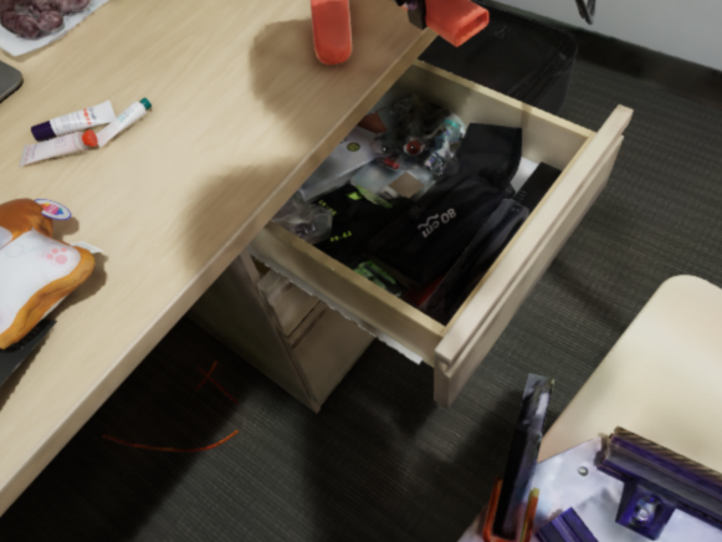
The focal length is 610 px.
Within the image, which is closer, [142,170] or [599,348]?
[142,170]

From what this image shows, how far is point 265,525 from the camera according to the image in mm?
1140

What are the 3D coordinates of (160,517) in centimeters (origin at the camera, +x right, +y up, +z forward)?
(-38.5, -47.4, 116.7)

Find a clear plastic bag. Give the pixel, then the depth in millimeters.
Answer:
(409, 148), 817 millimeters

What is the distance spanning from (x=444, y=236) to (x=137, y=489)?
0.873m

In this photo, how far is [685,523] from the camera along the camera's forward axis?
375mm

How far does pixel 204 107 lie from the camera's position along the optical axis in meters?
0.637

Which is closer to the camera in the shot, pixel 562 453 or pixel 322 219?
pixel 562 453

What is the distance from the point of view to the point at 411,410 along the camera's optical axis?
4.020 feet

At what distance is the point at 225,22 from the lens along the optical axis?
70.9 centimetres

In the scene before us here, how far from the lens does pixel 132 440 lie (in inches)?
49.34

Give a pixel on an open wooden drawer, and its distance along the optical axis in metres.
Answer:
[457,359], 0.611 metres

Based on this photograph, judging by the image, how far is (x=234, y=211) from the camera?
55.9cm

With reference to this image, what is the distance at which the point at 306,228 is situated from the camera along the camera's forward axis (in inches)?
27.67

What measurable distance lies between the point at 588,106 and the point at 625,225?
1.270 feet

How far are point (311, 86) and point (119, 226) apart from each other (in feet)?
0.792

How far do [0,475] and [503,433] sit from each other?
92.8cm

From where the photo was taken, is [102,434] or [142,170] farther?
[102,434]

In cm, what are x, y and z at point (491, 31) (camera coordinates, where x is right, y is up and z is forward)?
(31.7, 58.1, 147.7)
